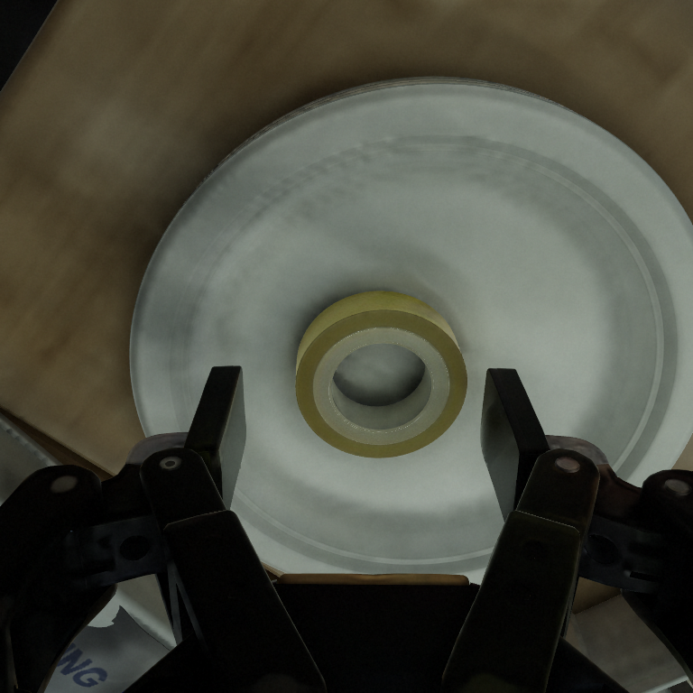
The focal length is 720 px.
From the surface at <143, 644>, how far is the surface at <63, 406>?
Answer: Approximately 8.0 centimeters
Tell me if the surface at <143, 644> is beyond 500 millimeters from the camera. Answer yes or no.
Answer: No
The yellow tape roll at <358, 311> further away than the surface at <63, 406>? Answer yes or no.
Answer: No
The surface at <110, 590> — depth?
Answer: Approximately 13.6 centimeters
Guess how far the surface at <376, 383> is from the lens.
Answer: Approximately 20.5 centimeters
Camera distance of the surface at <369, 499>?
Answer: Approximately 22.6 centimeters
